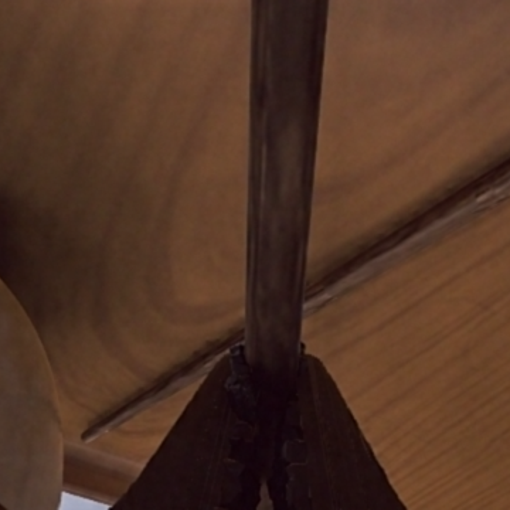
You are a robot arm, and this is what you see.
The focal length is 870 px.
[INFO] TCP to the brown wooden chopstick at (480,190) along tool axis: 6.8 centimeters
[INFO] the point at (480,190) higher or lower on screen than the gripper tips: higher
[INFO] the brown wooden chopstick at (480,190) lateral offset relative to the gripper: right 3.7 centimeters
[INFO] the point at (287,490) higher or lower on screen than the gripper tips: lower
